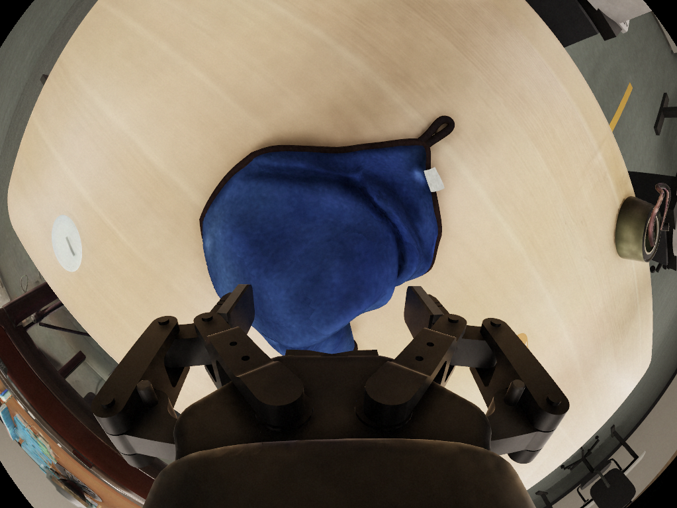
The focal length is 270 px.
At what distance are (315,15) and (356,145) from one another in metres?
0.13

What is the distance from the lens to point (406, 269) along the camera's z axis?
0.18 m

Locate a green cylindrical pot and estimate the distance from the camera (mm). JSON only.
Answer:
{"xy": [638, 214], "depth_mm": 204}

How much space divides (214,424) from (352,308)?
0.358 feet

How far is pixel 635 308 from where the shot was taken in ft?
0.96

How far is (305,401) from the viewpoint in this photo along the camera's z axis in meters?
0.06

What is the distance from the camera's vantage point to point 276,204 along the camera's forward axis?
7.65 inches

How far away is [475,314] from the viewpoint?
0.862 ft

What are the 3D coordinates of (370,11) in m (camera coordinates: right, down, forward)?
(0.029, -0.221, 0.179)

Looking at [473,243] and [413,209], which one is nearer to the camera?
[413,209]

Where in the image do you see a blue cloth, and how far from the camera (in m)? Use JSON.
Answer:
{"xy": [268, 220], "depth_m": 0.190}

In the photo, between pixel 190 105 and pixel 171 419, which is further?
pixel 190 105

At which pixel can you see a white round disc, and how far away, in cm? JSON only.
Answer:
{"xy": [71, 261], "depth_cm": 22.5}

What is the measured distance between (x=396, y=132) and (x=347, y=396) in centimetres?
20.8

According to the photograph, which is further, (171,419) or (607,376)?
(607,376)

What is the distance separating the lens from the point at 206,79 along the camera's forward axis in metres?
0.19

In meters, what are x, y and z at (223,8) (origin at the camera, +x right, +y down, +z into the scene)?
(-0.110, -0.234, 0.169)

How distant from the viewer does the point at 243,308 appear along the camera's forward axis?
127 millimetres

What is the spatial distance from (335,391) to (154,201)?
0.25 metres

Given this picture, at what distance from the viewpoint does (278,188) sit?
197 millimetres
